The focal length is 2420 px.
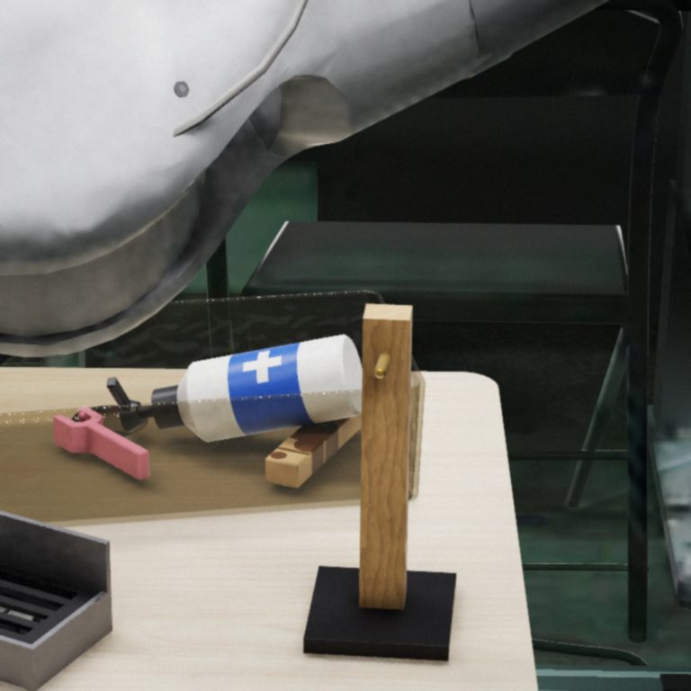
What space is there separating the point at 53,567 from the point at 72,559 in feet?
0.049

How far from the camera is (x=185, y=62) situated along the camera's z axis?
27.38 inches

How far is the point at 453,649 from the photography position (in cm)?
127.1

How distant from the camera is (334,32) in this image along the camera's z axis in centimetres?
72.4

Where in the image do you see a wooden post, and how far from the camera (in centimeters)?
[413, 614], 128.5 centimeters

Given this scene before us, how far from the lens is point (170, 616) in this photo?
1300mm

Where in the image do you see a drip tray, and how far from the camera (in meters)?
(24, 536), 1.286 meters

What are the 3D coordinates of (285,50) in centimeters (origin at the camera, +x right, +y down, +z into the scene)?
(-1.8, -8.7, 71.8)

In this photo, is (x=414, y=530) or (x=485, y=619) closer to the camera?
(x=485, y=619)

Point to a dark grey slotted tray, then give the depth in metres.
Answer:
(16,589), 1.274 metres

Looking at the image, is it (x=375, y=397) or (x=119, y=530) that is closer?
(x=375, y=397)

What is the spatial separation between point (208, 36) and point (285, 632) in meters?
0.632

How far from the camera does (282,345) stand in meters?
1.469

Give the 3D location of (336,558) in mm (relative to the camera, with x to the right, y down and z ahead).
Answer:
(-5, 120, 1362)

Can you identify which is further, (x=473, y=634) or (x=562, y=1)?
(x=473, y=634)

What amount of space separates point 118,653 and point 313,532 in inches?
6.71

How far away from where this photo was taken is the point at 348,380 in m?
1.448

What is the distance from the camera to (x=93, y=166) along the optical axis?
0.682m

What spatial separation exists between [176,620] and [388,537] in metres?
0.124

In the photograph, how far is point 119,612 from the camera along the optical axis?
1.304 metres
